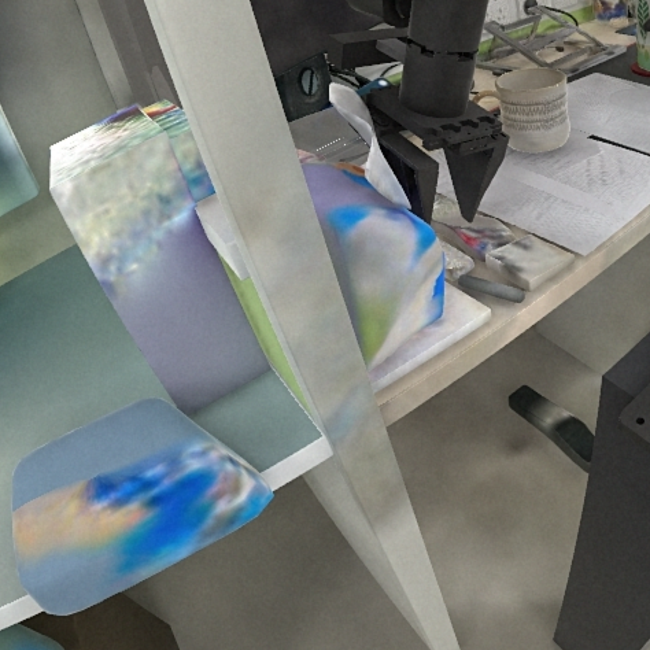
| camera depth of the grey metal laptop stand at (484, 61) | 93.3cm |
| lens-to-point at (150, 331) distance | 39.0cm |
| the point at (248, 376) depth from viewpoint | 45.3cm |
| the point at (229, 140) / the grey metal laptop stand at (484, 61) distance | 87.9cm |
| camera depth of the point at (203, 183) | 35.4cm |
